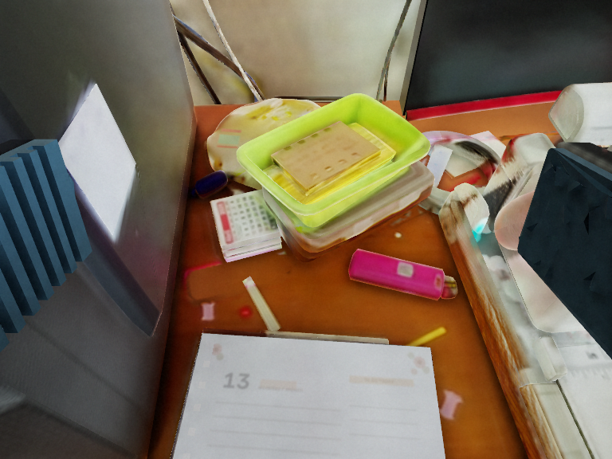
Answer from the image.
From the look of it, the dark brown cable located at [191, 59] is 42 centimeters from the camera.
From the look of it, the small calendar located at [248, 221] is 31 centimeters from the camera.
From the look of it, the spot at [256, 403] is 23 centimeters from the camera.
From the look of it, the bright pink lighter located at [387, 276] is 29 centimeters from the camera.
From the look of it, the spot at [355, 224] is 27 centimeters from the camera.
From the look of it, the spot at [524, 303] is 25 centimeters from the camera.
